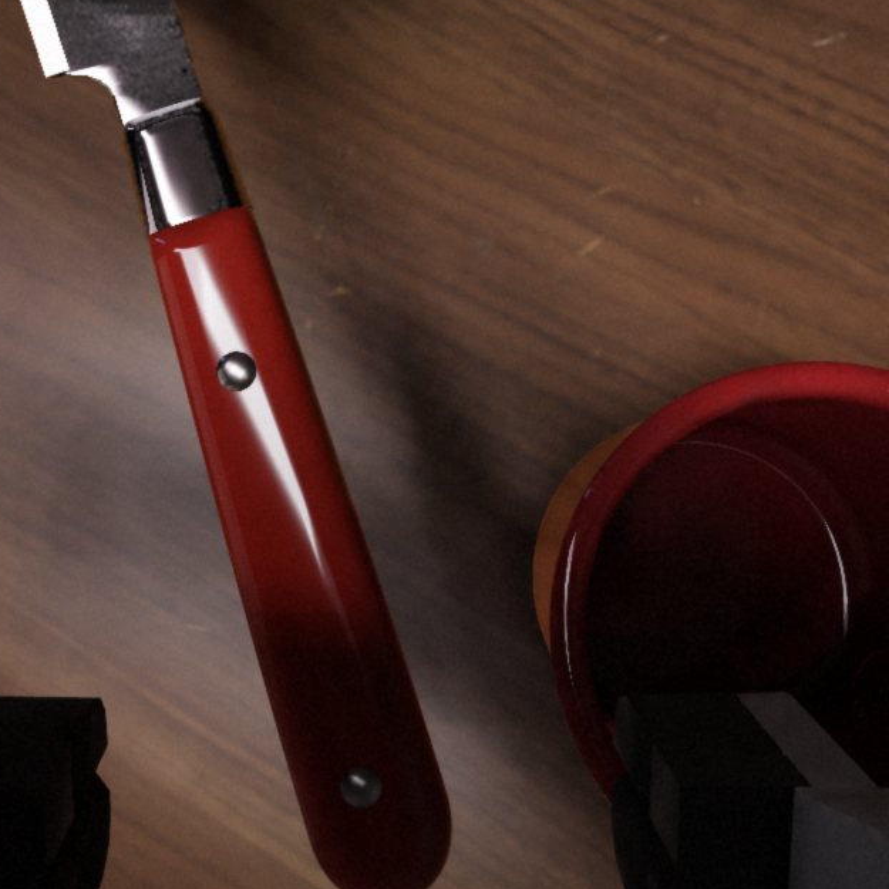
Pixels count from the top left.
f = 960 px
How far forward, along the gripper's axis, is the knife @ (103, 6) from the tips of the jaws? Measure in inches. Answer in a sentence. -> Projected onto the approach axis, the distance from the fingertips to the knife @ (103, 6) comes to 1.5 in.
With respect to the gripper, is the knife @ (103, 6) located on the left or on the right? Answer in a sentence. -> With the gripper as reference, the knife @ (103, 6) sits to the left.
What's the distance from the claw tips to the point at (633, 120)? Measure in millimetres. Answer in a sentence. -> The distance separating the point at (633, 120) from the fingertips is 206 mm.
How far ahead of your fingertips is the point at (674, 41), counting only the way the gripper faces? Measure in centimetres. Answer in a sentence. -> The along-axis distance from the fingertips to the point at (674, 41) works out to 18.0 cm.
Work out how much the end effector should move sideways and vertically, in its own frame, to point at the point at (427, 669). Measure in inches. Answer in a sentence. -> In the gripper's own frame, pointing the fingers straight at the point at (427, 669) calls for a shift of 0.7 in right and 2.4 in down.
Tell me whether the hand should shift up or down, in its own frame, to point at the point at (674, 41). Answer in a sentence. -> In the tool frame, the vertical direction toward the point at (674, 41) is up.
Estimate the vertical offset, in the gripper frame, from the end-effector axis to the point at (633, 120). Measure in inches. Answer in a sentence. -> The gripper's vertical error to the point at (633, 120), expressed in its own frame, is 3.1 in up.
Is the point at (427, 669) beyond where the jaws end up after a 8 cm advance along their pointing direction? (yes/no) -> yes
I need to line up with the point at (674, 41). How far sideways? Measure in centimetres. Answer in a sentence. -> Measured sideways from the fingers, the position of the point at (674, 41) is 8.5 cm right.
